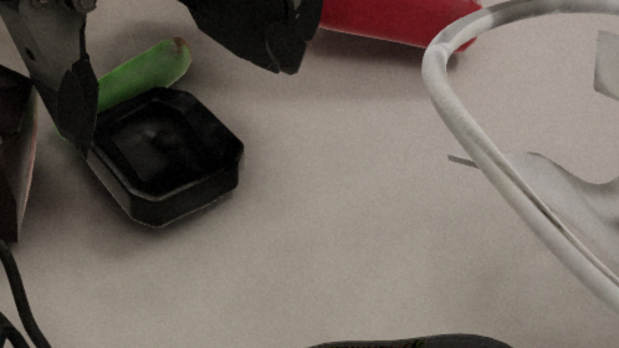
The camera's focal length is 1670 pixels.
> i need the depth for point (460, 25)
0.416m from the camera.
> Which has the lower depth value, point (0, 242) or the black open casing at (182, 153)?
Point (0, 242) is closer to the camera.
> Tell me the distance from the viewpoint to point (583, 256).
Approximately 0.342m.
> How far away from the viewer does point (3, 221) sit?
I'd estimate 0.509m.
